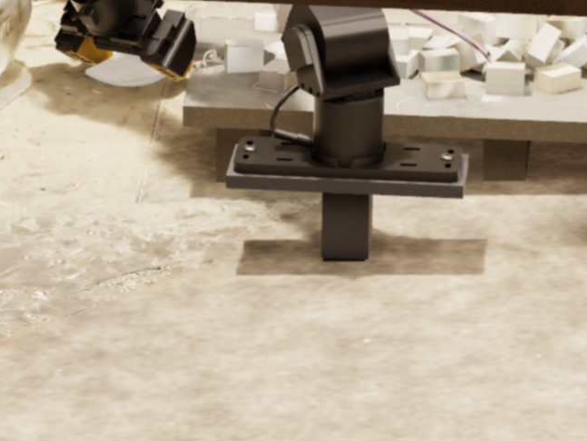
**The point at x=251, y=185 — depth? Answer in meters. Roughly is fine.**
3.8 meters from the camera.

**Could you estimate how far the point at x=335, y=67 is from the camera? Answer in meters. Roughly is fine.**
Its depth is about 3.7 meters.

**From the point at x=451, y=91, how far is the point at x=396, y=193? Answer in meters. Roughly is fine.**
It's about 0.2 meters.

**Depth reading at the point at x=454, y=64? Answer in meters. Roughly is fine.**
The point at x=454, y=64 sits about 4.0 meters away.

